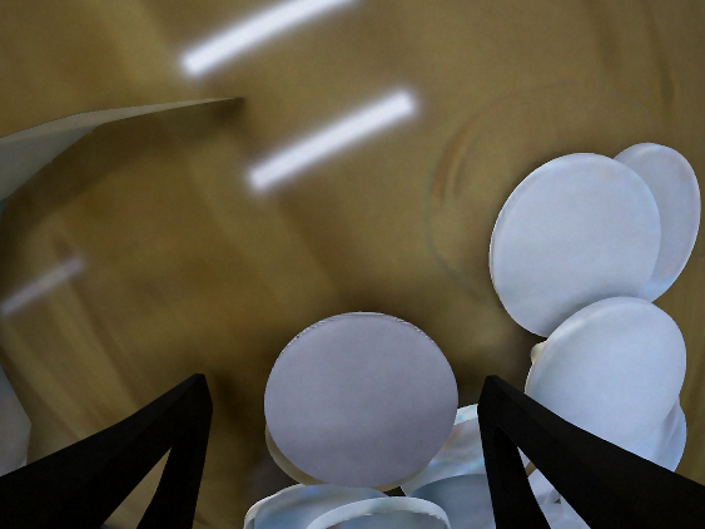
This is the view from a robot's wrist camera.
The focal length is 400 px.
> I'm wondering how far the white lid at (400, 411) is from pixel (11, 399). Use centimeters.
14.3 cm
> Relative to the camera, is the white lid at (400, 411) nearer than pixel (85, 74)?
no
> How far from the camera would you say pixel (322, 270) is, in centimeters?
10.4 cm
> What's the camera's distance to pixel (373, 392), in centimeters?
10.6 cm
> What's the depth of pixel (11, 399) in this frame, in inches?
4.3 in
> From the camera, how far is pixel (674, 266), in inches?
4.3 in
